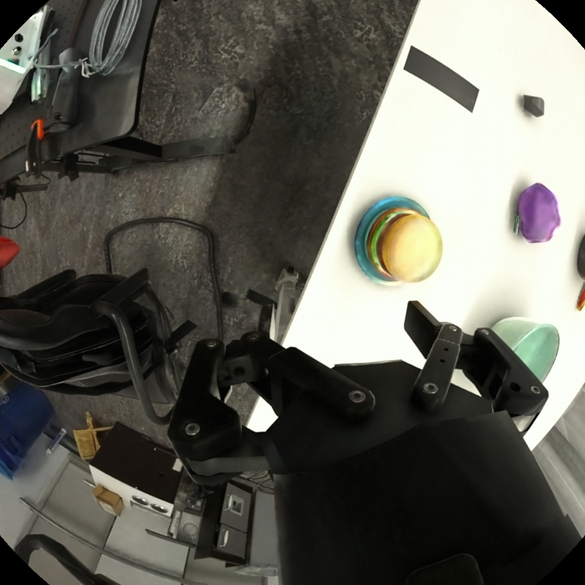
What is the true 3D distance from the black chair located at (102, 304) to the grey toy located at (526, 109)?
32.8 inches
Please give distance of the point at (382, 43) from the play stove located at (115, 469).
108.6 inches
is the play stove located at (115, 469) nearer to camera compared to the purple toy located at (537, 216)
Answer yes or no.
No
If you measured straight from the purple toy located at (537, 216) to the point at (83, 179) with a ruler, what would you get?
62.9 inches
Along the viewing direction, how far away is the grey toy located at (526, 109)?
8.0 inches
